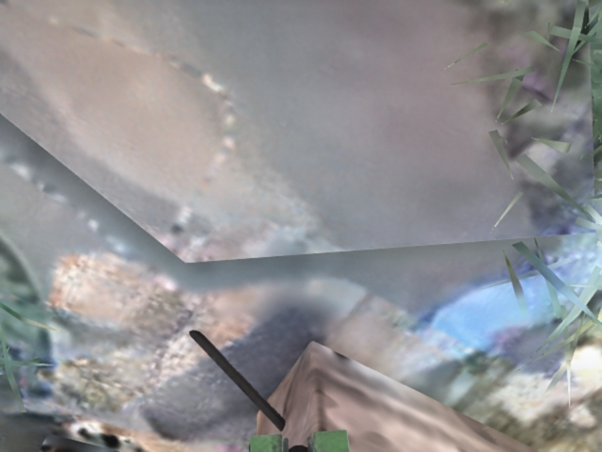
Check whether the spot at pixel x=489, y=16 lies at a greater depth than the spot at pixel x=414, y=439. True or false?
false
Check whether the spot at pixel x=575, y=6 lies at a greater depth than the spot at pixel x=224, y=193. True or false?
false
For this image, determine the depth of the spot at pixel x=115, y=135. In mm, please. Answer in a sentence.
Looking through the camera, the spot at pixel x=115, y=135 is about 183 mm away.
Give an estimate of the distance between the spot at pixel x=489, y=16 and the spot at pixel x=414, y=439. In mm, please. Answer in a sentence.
Between the spot at pixel x=489, y=16 and the spot at pixel x=414, y=439, the distance is 123 mm.
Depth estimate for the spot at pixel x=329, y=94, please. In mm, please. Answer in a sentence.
The spot at pixel x=329, y=94 is at a depth of 174 mm.
